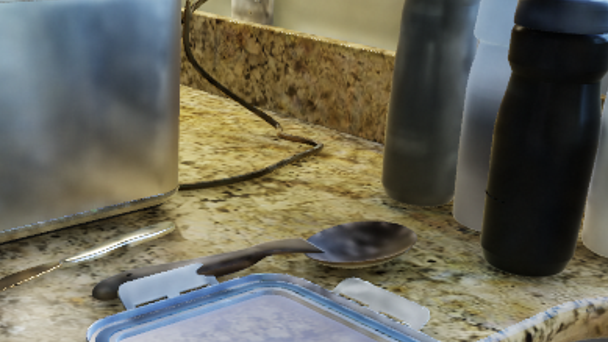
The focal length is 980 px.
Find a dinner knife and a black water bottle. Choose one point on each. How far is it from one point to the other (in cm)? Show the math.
Dinner knife: at (147, 236), depth ≈ 75.8 cm
Black water bottle: at (521, 178), depth ≈ 69.9 cm
Offset in the image plane ≈ 27.5 cm
Depth offset = 75.8 - 69.9 = 5.9 cm
Distance = √(offset in the image plane² + depth offset²) = √(27.5² + 5.9²) = 28.1 cm
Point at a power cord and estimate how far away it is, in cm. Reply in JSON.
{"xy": [297, 156], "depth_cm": 99.0}
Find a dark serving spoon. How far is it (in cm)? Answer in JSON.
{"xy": [352, 238], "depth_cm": 76.4}
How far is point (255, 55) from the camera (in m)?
1.19
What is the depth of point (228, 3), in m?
1.24
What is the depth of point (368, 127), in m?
1.08
